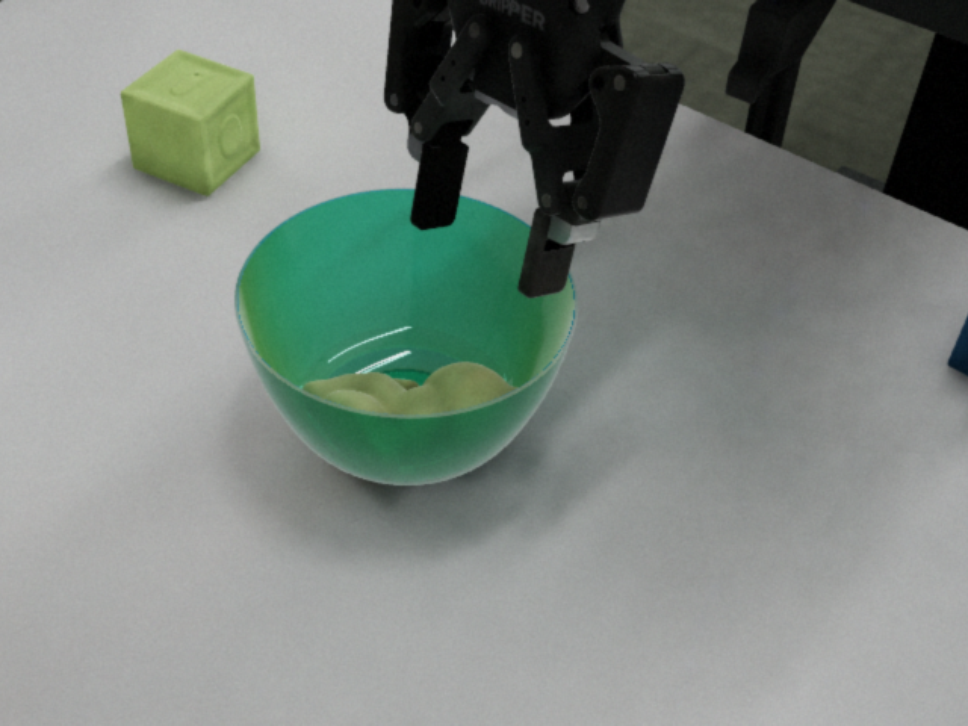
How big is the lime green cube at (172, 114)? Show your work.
Real span ≈ 8.8 cm
Edges: (121, 96), (259, 146)
Span in pixels = √((259 - 121)² + (146 - 96)²) = 147 px
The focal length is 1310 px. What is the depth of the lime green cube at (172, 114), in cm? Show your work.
Depth = focal length × real span / span in pixels = 1310 × 8.8 / 147 = 78.4 cm
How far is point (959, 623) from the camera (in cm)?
55.9
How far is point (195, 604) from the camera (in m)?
0.558
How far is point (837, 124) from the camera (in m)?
2.126
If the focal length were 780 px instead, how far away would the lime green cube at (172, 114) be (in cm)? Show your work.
Depth = focal length × real span / span in pixels = 780 × 8.8 / 147 = 46.7 cm
